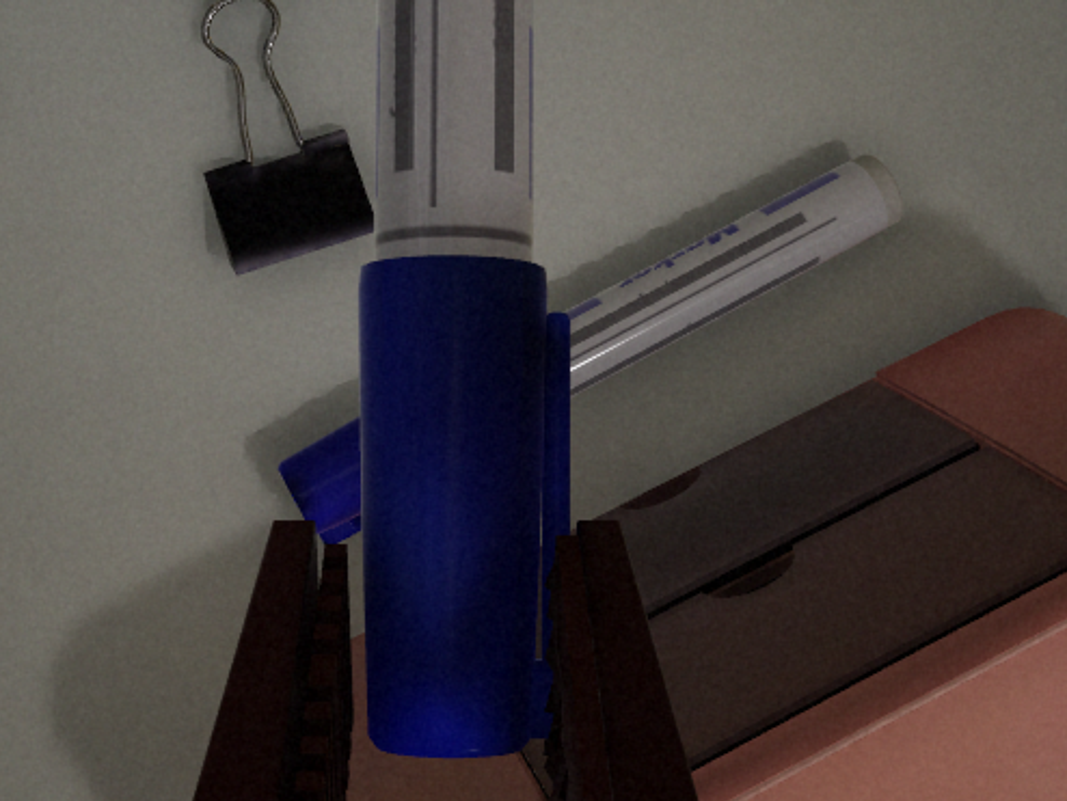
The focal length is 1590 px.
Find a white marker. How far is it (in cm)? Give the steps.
Location: (642, 318)
Edges: (705, 237), (742, 306)
Apparent size = √((742 − 705)² + (306 − 237)²) = 78 px
Actual size ≈ 1.5 cm
Depth = focal length × actual size / apparent size = 1590 × 1.5 / 78 = 30.6 cm
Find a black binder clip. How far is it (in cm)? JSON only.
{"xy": [245, 197], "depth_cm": 27.4}
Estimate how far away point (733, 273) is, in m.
0.290
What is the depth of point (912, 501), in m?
0.276
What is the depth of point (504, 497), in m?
0.140
